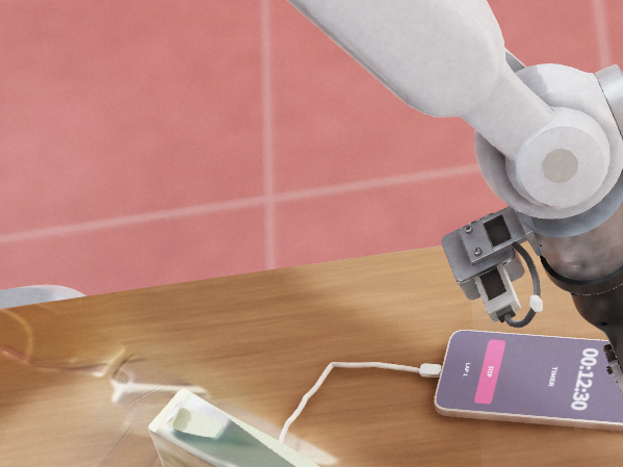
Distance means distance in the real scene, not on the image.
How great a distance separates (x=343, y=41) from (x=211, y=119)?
162.8 centimetres

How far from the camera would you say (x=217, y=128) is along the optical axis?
3269 mm

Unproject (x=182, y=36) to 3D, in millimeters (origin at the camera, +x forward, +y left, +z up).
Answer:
(3375, 157, 239)

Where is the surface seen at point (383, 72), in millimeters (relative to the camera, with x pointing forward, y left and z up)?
(1666, -43, 96)

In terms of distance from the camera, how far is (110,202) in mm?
3229

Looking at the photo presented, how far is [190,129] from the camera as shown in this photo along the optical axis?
3.276m

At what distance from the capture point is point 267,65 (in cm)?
331.7

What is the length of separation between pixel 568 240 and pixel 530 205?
0.159 ft

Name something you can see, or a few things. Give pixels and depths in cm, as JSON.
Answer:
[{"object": "tissue box", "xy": [196, 432], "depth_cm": 201.5}]

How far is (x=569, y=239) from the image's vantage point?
1756mm

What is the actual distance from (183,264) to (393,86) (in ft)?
4.900

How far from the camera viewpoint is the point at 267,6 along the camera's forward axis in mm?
3378

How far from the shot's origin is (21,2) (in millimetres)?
3468

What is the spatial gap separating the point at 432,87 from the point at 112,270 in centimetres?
152.7

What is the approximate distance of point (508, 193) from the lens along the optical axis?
172.0 centimetres
